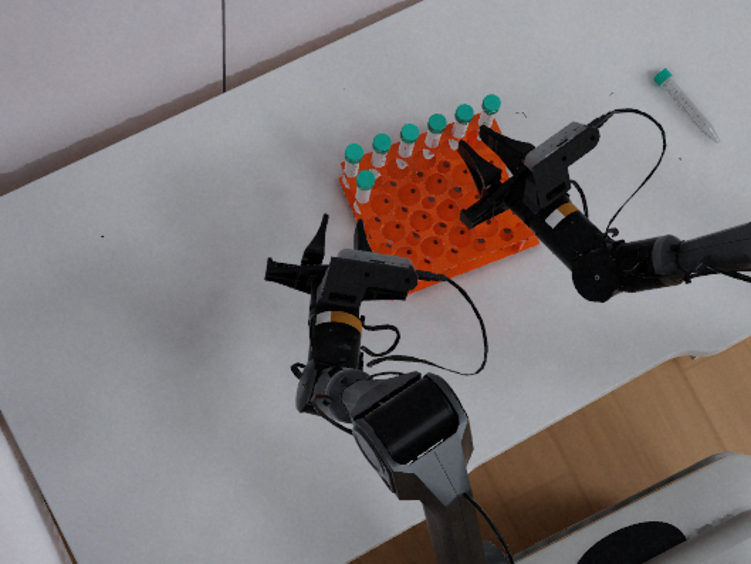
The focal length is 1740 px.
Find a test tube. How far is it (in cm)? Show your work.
Location: (686, 102)
Edge pixels: (666, 80), (719, 143)
Span in the image = sqrt((719 - 666)^2 + (143 - 80)^2) = 82 px
True span: about 10.7 cm
Distance = focal length * true span / span in the image = 1740 * 10.7 / 82 = 227.0 cm
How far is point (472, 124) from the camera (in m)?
2.169
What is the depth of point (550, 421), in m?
2.113
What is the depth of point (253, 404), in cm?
207.6
